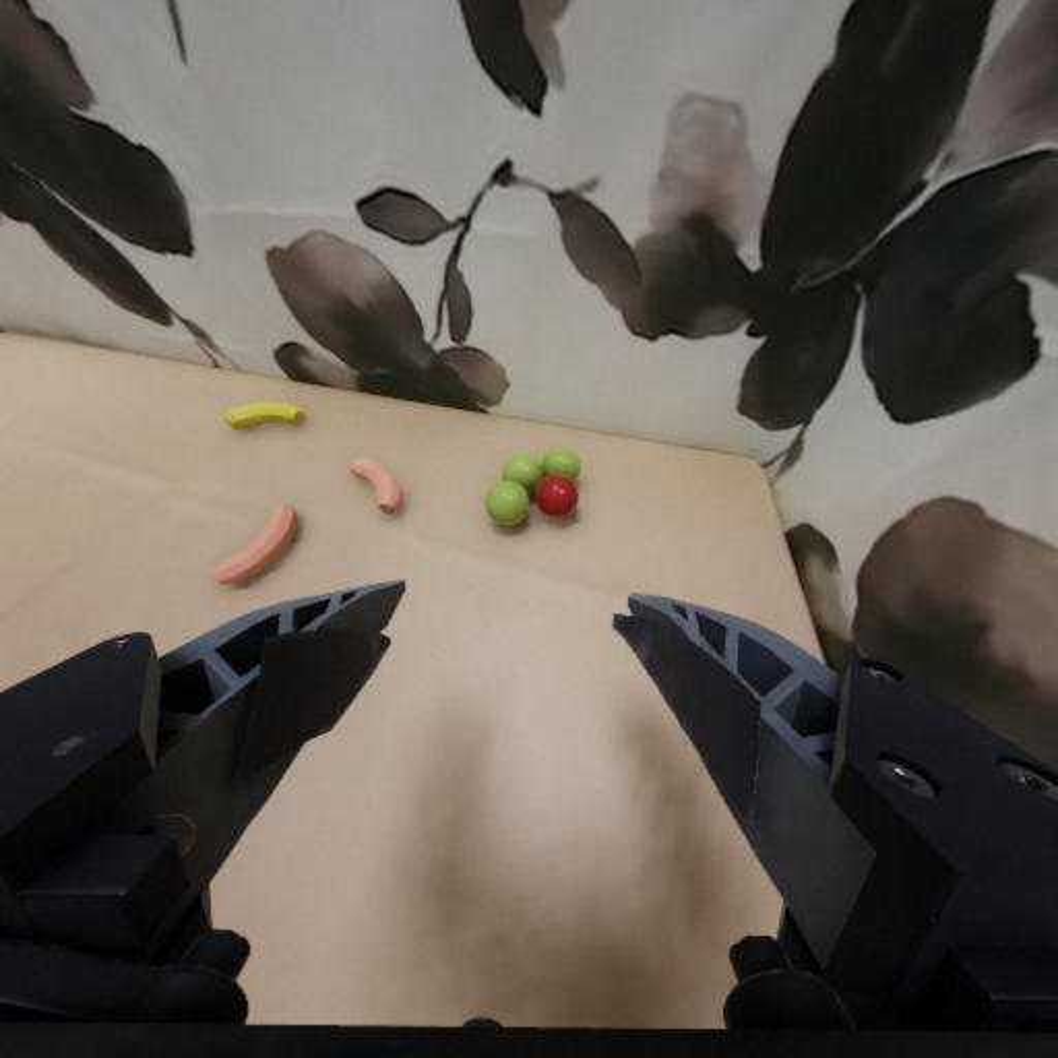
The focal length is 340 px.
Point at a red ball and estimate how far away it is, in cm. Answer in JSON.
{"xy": [565, 492], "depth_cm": 25.5}
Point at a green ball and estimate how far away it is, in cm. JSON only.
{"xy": [501, 494], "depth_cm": 24.9}
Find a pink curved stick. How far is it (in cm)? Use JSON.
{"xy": [391, 503], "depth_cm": 26.4}
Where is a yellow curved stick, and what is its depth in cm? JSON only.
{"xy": [282, 412], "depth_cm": 32.3}
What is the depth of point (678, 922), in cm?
14.9
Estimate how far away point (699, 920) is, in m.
0.15
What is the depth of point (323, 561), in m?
0.25
